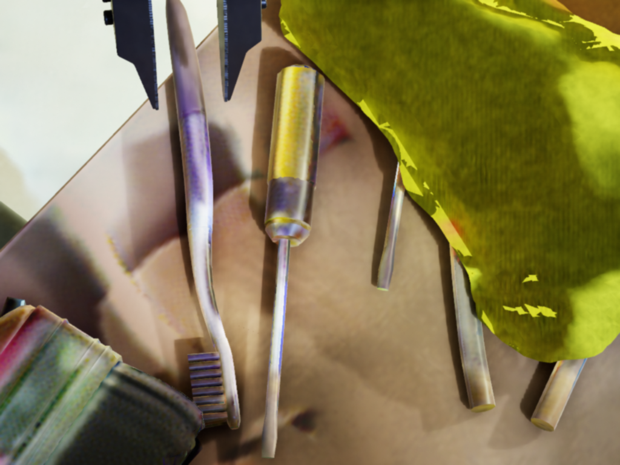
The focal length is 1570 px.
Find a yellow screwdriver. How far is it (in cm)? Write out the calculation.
Location: (300, 91)
Opposite edges: (266, 457), (302, 64)
Size in the image = sqrt((302 - 266)**2 + (457 - 64)**2) = 395 px
Real size ~ 15.5 cm
Depth = focal length * real size / size in the image = 1570 * 15.5 / 395 = 61.6 cm
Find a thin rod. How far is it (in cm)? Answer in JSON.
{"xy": [386, 257], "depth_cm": 59.7}
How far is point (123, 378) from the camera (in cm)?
55.3
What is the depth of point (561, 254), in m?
0.567
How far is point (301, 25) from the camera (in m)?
0.610
